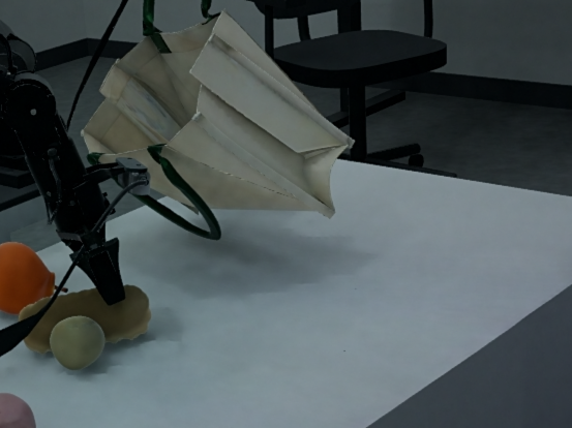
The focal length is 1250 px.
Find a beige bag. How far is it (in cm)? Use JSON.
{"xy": [245, 92], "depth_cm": 150.0}
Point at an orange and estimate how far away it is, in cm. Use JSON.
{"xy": [23, 287], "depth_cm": 150.1}
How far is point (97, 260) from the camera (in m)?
1.371
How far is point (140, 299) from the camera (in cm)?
142.4
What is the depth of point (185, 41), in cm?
158.6
